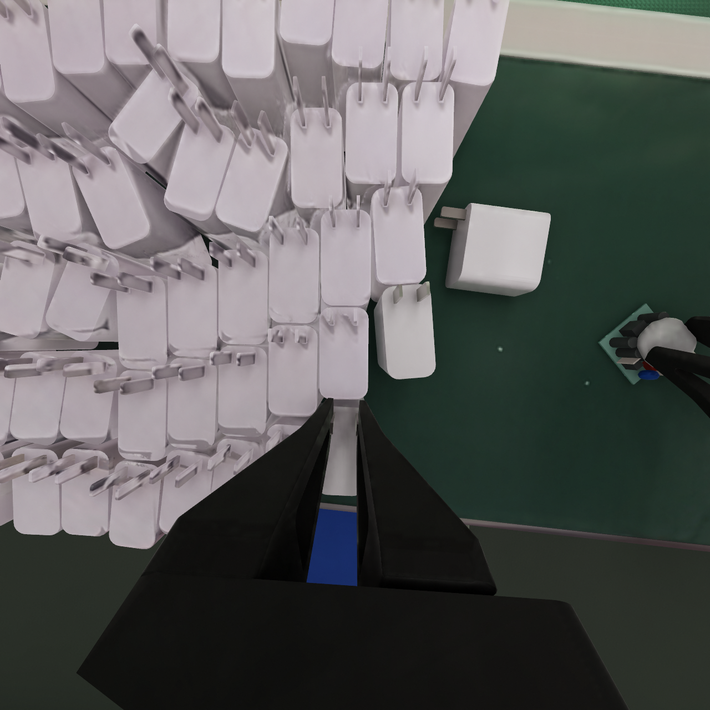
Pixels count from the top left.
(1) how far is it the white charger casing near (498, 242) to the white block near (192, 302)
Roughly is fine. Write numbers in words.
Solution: nineteen centimetres
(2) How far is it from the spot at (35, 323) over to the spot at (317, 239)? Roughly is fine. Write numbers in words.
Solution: sixteen centimetres
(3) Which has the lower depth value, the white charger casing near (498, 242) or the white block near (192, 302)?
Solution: the white block
